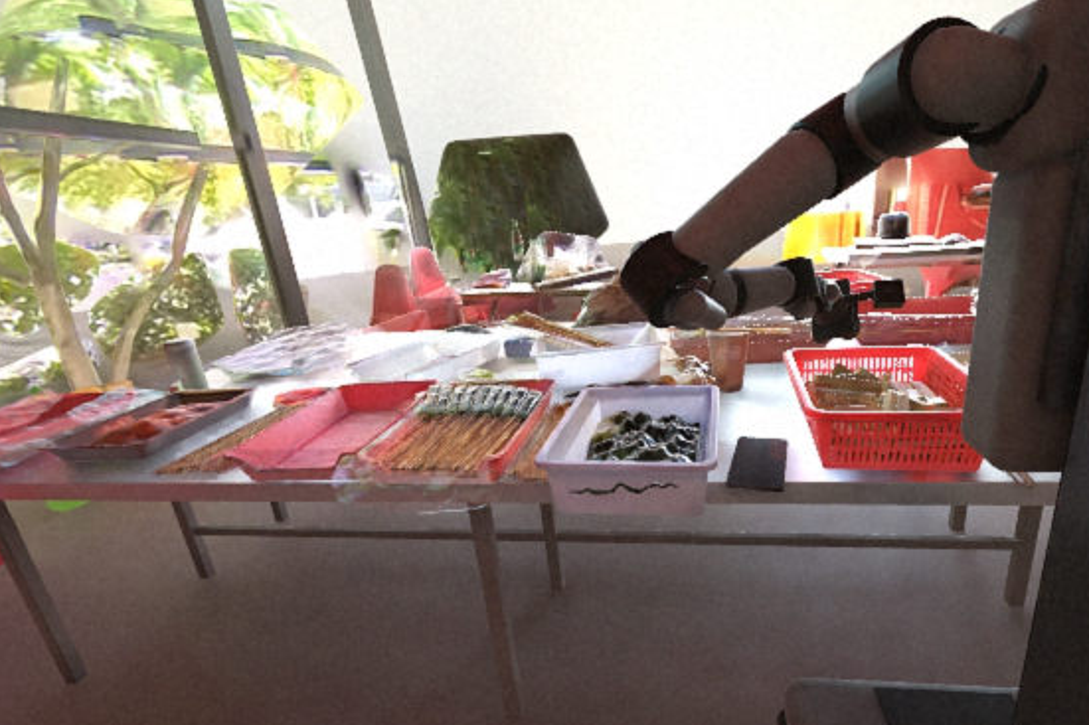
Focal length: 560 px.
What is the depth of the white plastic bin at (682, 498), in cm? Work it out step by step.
Real size: about 24.3 cm
Edge pixels: (540, 451), (717, 451)
Size in pixels = 717 - 540 = 177 px
Distance from the camera = focal length * real size / size in pixels = 560 * 24.3 / 177 = 76.9 cm
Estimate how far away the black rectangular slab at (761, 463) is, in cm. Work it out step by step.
Real size: about 8.3 cm
Edge pixels: (731, 461), (786, 466)
Size in pixels = sqrt((786 - 731)^2 + (466 - 461)^2) = 55 px
Distance from the camera = focal length * real size / size in pixels = 560 * 8.3 / 55 = 84.5 cm
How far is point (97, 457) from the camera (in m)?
1.13
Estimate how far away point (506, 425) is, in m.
1.00
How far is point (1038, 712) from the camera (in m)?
0.54
